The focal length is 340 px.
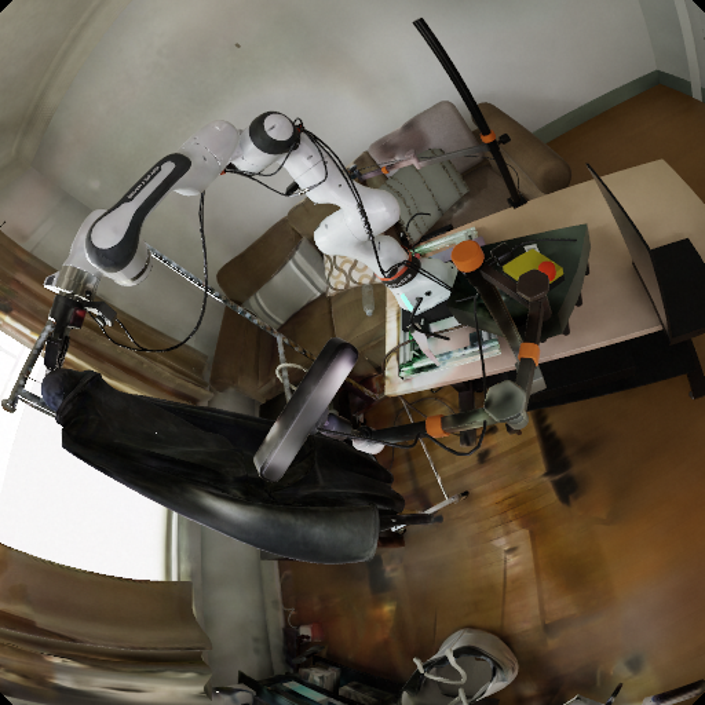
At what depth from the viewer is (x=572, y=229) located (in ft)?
2.28

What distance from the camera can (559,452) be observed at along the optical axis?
124.0 cm

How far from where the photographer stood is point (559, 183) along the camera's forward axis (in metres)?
1.13

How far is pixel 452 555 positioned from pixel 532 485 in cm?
48.6

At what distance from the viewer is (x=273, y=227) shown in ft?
6.76

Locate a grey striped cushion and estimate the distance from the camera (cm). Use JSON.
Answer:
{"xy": [304, 282], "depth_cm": 206.7}

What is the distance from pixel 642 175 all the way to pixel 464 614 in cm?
187.8

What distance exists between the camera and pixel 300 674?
114.9cm

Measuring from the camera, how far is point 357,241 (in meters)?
0.85

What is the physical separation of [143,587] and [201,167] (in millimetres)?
1596

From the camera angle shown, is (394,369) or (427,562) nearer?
(394,369)

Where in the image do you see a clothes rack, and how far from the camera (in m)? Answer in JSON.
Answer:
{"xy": [26, 397], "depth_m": 0.395}

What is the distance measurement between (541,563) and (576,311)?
3.448 ft

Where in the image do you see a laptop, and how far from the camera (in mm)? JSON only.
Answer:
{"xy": [672, 303], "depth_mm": 545}

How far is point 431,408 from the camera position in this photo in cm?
176.3

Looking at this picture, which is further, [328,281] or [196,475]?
[328,281]

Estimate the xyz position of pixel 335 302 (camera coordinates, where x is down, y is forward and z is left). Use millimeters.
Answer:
(-294, 1954, 101)

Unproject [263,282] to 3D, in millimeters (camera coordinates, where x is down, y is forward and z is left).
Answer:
(-473, 2209, 604)

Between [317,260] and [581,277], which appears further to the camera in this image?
[317,260]

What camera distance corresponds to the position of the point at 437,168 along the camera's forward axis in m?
1.61
